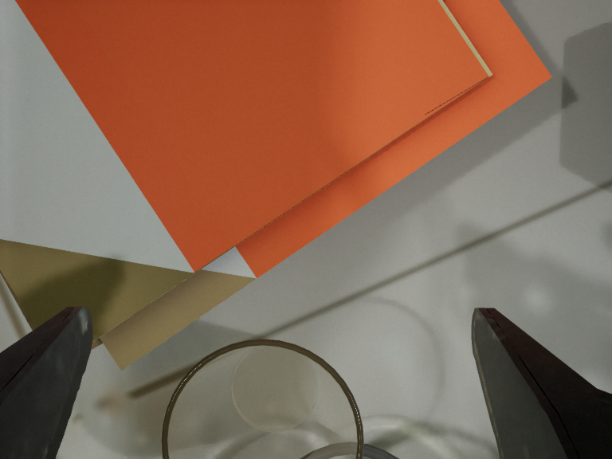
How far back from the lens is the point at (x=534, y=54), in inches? Around 9.9 in.
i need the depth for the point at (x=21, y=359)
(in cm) 9.0 cm.
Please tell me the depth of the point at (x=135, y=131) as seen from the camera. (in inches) Approximately 9.9 in.
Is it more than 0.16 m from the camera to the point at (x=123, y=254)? Yes.
